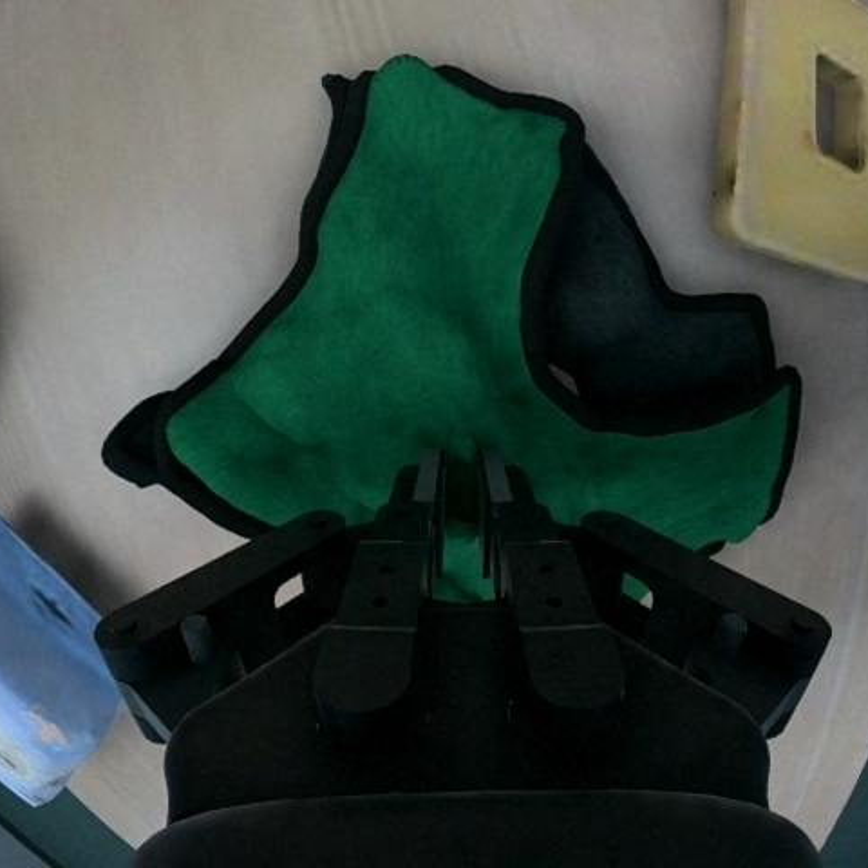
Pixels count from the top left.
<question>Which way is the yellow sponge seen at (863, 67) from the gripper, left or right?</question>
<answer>right</answer>
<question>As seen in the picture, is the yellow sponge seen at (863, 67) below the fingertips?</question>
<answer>no</answer>
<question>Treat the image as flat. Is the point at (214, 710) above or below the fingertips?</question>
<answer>below</answer>
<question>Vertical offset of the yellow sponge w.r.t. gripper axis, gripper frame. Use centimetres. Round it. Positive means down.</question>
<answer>-15</answer>
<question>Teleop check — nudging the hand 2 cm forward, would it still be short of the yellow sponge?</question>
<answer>no</answer>
